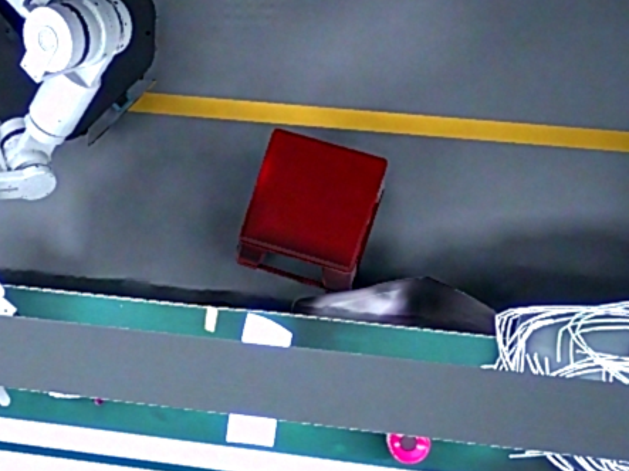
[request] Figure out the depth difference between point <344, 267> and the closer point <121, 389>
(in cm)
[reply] 133 cm
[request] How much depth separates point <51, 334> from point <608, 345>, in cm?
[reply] 97 cm
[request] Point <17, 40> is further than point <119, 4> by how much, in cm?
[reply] 81 cm
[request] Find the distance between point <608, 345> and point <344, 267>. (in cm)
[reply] 62 cm
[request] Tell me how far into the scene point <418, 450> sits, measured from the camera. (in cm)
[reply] 173 cm
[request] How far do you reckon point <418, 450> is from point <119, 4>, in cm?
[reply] 99 cm
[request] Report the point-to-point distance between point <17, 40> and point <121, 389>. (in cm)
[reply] 181 cm
